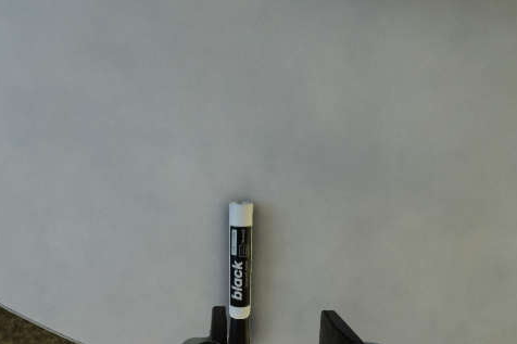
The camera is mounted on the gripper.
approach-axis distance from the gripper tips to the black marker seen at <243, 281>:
8.8 centimeters
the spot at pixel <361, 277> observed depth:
27.4 centimeters
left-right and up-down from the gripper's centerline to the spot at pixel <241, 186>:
0.7 centimeters left, 6.7 centimeters up
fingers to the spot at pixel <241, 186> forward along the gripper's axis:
10.5 centimeters
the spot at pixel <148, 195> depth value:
25.4 centimeters
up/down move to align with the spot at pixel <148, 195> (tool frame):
5.9 centimeters up
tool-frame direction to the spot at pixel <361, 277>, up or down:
down
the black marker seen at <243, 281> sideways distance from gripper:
0.6 centimeters left
